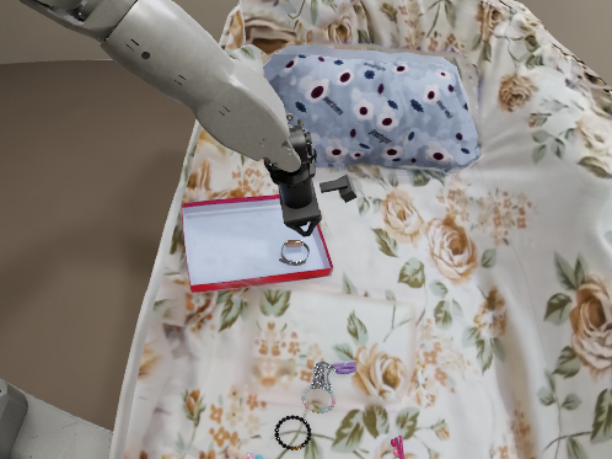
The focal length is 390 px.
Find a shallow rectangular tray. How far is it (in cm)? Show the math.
Location: (230, 230)
Endpoints: (184, 249), (321, 232)
Size in the image = √((321 − 184)² + (249 − 232)²) = 138 px
Actual size ≈ 30.0 cm
Depth = focal length × actual size / size in the image = 390 × 30.0 / 138 = 84.8 cm
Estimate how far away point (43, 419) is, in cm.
72.8
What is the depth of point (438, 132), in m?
0.938
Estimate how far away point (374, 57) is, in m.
0.943
